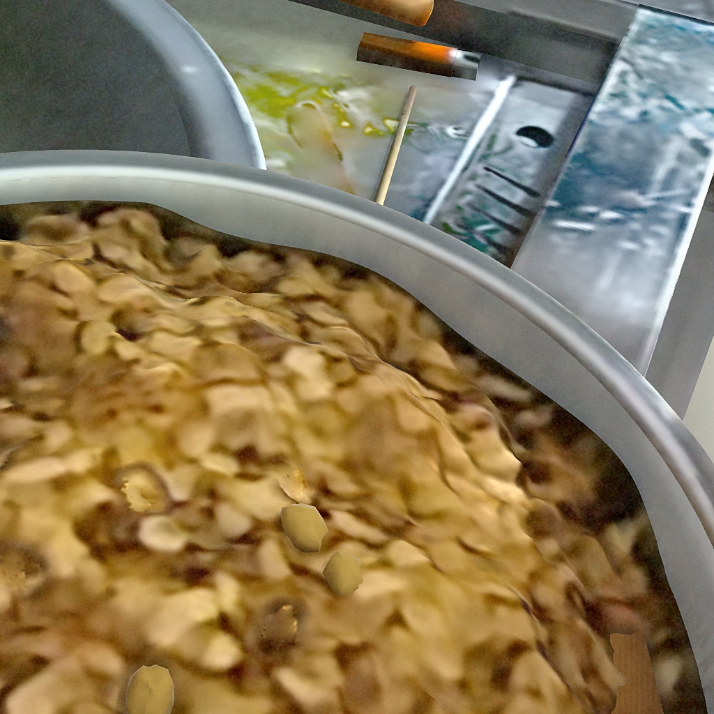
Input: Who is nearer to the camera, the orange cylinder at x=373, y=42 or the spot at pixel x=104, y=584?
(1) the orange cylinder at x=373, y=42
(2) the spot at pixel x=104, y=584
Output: 2
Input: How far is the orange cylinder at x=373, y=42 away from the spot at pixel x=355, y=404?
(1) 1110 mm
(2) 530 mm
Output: 2
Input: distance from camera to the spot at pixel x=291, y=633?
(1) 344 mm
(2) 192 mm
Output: 1
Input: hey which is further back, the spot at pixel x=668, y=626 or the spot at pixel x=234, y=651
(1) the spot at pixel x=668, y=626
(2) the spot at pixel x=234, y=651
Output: 1
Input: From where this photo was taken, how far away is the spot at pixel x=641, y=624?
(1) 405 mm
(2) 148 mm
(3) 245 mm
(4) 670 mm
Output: 1
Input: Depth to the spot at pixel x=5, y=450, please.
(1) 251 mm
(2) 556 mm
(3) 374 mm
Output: 3
